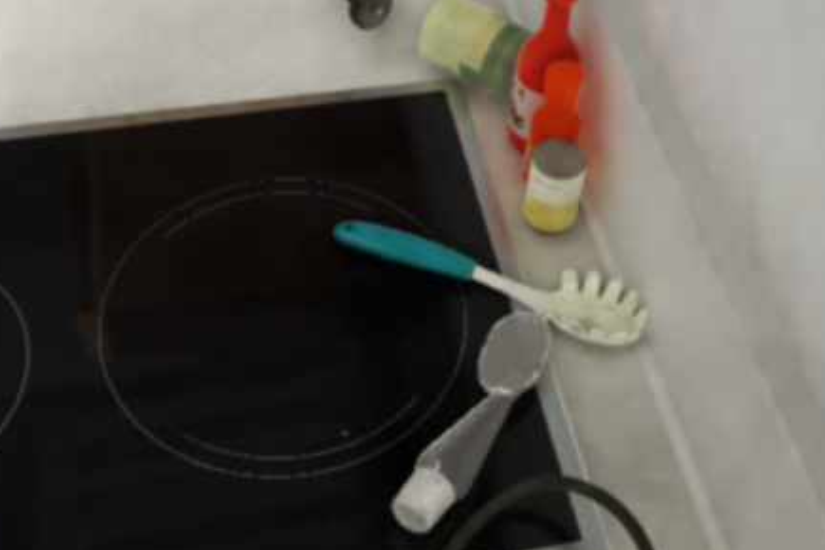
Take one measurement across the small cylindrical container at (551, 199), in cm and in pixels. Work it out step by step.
True size ~ 5.1 cm
Edges: (544, 235), (563, 140)
Size in the image = sqrt((563 - 544)**2 + (235 - 140)**2) = 97 px
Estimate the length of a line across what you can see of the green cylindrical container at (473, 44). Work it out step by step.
True size ~ 4.0 cm
Edges: (458, 74), (491, 10)
Size in the image = sqrt((491 - 458)**2 + (74 - 10)**2) = 72 px
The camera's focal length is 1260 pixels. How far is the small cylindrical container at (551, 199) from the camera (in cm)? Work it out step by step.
Depth = focal length * true size / size in the image = 1260 * 5.1 / 97 = 66.2 cm
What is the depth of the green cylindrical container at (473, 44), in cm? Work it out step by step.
Depth = focal length * true size / size in the image = 1260 * 4.0 / 72 = 70.0 cm
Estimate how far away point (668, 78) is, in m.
0.594
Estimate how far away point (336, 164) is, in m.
0.676
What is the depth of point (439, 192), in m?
0.668
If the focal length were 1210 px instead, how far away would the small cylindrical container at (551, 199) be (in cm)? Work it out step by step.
Depth = focal length * true size / size in the image = 1210 * 5.1 / 97 = 63.6 cm
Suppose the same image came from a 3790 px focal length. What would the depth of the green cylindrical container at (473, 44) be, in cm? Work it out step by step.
Depth = focal length * true size / size in the image = 3790 * 4.0 / 72 = 210.6 cm
